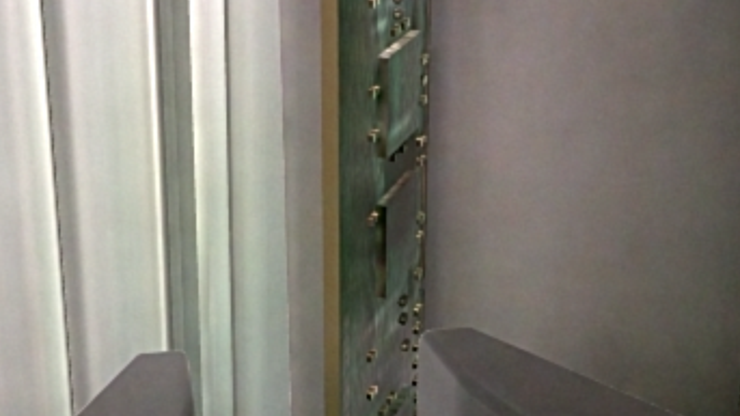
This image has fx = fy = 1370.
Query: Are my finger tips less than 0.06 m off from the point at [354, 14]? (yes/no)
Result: yes
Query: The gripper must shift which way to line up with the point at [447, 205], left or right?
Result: That's right.
